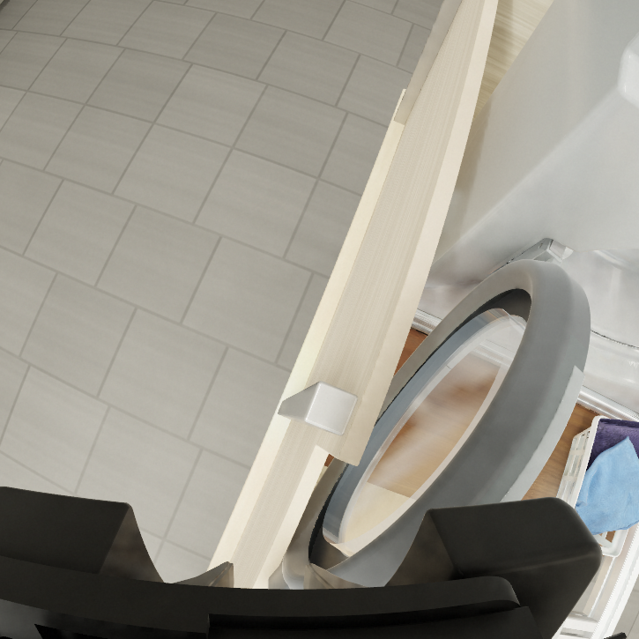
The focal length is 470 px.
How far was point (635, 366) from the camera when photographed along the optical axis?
1.357ft

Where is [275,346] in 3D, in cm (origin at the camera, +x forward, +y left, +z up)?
(135.4, 12.8, -8.0)

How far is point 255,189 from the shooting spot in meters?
1.445

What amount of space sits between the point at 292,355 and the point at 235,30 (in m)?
1.286

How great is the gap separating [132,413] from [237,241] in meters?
0.608

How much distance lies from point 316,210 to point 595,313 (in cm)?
112.0

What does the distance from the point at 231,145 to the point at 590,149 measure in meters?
1.447

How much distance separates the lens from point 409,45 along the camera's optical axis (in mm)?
1651

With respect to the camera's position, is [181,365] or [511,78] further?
[181,365]

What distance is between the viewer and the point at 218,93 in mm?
1505

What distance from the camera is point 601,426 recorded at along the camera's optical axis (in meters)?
0.443

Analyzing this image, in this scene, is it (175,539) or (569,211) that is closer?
(569,211)

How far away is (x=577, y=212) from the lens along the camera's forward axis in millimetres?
220

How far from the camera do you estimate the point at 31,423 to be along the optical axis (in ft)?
3.992

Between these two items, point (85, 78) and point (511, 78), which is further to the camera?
point (85, 78)

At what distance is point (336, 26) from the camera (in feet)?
5.349

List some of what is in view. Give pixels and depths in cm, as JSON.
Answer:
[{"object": "white basket", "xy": [575, 480], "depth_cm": 45.3}]

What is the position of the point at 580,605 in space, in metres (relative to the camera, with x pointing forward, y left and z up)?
(1.302, -0.984, -1.015)
